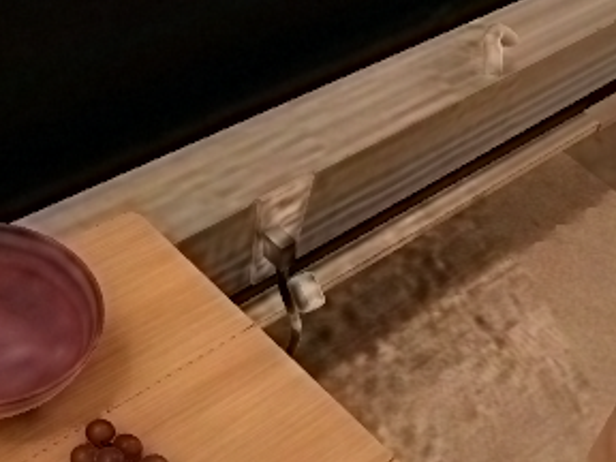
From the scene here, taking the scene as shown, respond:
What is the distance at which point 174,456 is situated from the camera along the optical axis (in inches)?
27.89

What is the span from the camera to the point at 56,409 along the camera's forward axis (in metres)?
0.72

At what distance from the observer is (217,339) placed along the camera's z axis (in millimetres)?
788

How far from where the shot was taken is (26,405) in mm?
657

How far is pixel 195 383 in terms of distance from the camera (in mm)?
755

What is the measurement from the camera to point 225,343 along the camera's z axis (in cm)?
78.6

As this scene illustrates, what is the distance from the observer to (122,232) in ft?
2.78

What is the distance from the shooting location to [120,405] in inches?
28.73
